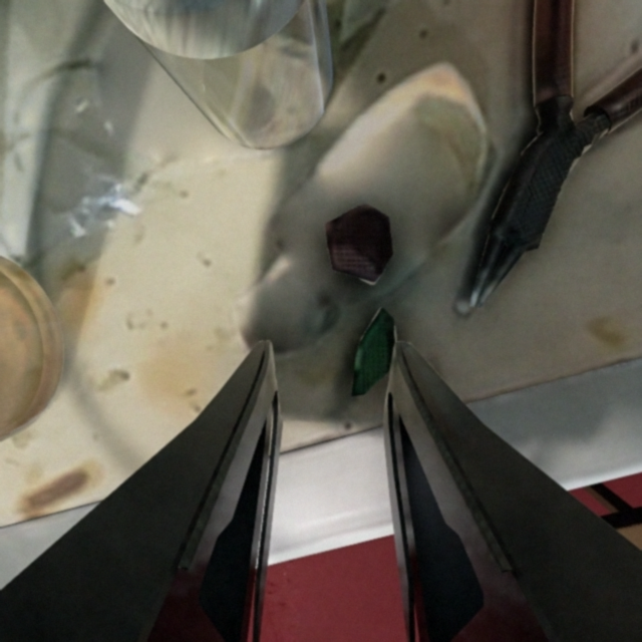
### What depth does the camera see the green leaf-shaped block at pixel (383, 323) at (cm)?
The camera is 11.3 cm from the green leaf-shaped block at pixel (383, 323).

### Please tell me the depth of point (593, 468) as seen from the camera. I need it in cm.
The camera is 11.8 cm from point (593, 468).

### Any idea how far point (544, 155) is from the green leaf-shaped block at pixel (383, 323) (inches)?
It comes to 2.4 in.

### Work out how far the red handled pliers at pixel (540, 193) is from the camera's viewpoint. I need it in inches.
4.2 in, roughly.

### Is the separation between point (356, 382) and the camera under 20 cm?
Yes.

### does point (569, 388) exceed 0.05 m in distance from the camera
Yes.

